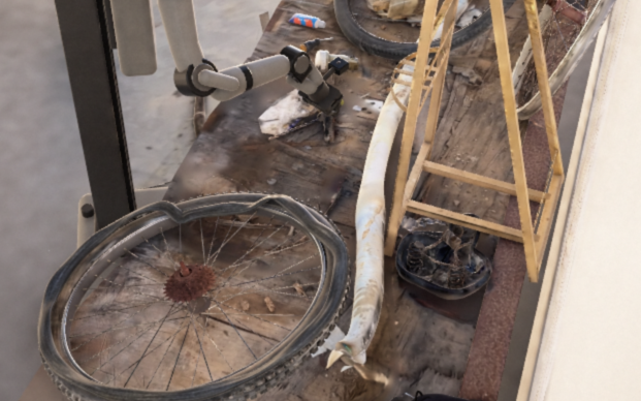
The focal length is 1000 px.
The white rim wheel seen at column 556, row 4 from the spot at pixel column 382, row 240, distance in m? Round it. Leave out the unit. 0.8
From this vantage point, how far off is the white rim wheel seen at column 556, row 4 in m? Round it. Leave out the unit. 2.5
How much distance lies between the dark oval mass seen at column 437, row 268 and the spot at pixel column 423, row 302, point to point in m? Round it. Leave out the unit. 0.1
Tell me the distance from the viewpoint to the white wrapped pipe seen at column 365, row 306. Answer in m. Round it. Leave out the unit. 2.1
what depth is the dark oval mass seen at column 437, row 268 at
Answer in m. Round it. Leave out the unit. 2.3
